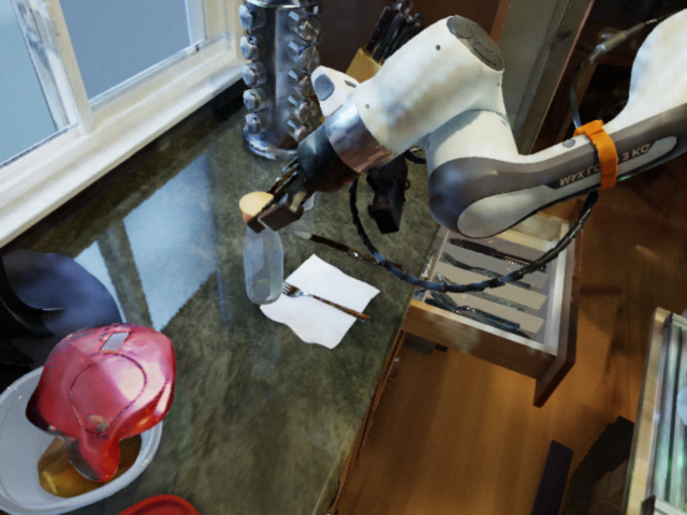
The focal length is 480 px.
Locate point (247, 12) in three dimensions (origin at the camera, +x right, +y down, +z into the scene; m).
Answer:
(-0.182, -0.463, 0.903)

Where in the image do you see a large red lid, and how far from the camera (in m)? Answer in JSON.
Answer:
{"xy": [135, 368], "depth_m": 0.594}

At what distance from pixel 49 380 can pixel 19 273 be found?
30.3 centimetres

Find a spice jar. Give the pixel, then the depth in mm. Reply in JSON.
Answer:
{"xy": [256, 46], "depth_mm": 944}

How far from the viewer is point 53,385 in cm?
55.1

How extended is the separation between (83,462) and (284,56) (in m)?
0.797

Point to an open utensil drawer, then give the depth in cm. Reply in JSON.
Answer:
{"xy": [554, 351], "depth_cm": 89.3}

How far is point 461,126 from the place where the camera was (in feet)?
1.614

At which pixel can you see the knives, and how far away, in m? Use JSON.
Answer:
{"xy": [320, 240], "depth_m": 0.917}

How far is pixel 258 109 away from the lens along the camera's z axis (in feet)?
3.423

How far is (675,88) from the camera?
0.426 m

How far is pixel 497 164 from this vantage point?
451 millimetres

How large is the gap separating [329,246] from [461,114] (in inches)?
17.83

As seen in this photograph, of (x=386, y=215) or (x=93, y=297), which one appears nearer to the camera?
(x=386, y=215)

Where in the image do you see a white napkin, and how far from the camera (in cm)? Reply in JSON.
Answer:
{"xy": [311, 323], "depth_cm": 77.9}

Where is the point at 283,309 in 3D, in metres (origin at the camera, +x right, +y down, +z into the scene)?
(-0.099, 0.086, 0.794)

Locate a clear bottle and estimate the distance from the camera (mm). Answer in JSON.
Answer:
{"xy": [259, 251], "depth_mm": 673}

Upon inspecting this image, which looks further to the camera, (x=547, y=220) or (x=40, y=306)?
(x=547, y=220)

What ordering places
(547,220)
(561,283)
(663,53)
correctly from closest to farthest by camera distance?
(663,53) < (561,283) < (547,220)

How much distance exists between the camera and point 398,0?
1010 mm

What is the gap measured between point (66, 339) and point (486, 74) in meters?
0.590

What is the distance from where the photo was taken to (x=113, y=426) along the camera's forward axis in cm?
51.8

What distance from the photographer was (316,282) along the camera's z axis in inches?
33.21
